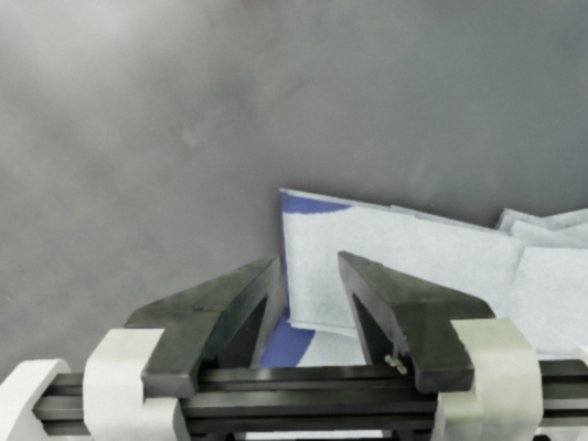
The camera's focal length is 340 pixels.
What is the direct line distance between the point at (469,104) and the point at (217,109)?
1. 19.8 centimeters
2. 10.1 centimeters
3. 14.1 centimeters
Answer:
3
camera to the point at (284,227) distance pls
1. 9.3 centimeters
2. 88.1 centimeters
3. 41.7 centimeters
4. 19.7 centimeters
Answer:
4
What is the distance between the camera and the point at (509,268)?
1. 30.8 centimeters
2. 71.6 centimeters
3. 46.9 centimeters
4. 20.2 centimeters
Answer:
4
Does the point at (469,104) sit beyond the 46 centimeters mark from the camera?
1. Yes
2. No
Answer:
2
